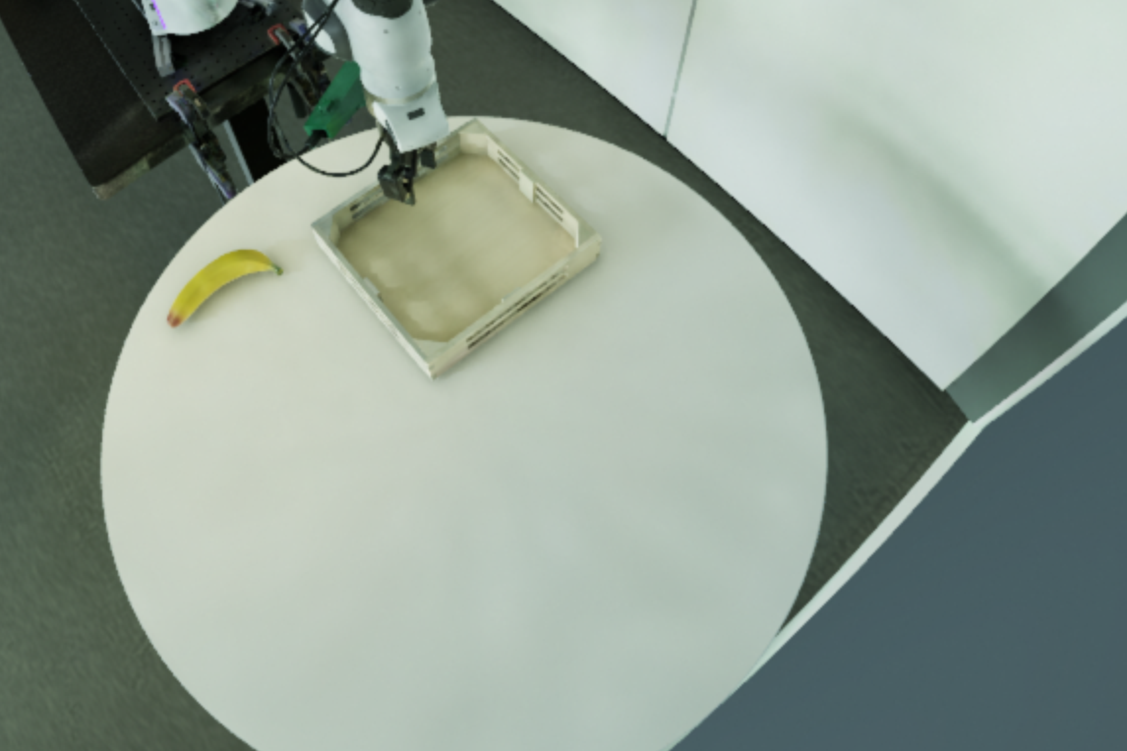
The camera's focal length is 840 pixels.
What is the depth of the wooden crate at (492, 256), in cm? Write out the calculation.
Actual span ≈ 30.6 cm
Opposite edges: (368, 304), (540, 177)
Span in pixels = √((540 - 368)² + (304 - 177)²) = 214 px
Depth = focal length · actual span / span in pixels = 840 · 30.6 / 214 = 120.1 cm
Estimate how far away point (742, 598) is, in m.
0.987
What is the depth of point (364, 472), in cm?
104.7
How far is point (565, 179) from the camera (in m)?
1.259
